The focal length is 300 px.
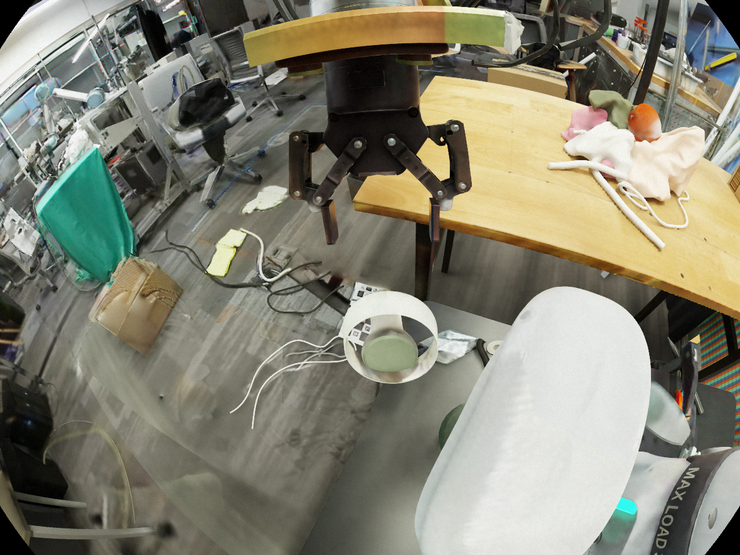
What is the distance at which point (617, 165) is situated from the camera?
0.397 metres

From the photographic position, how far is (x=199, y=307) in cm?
147.3

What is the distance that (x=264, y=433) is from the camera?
3.528 feet

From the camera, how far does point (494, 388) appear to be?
0.386 feet

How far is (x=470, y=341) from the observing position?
1.147 feet

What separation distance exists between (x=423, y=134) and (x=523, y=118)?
0.518m

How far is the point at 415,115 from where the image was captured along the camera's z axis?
0.681 feet

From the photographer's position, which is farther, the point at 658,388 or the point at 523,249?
the point at 523,249

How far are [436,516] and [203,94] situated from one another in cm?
176.6

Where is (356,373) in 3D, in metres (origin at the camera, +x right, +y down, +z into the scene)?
(-0.056, 0.392, 1.184)

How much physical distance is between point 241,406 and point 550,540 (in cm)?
133.4

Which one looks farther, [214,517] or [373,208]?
[214,517]

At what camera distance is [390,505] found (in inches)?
10.26

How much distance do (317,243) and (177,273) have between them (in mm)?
963

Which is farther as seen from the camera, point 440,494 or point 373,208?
point 373,208

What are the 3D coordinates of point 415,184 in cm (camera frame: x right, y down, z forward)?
(7.1, -14.5, 45.0)

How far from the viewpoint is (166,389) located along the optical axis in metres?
1.219
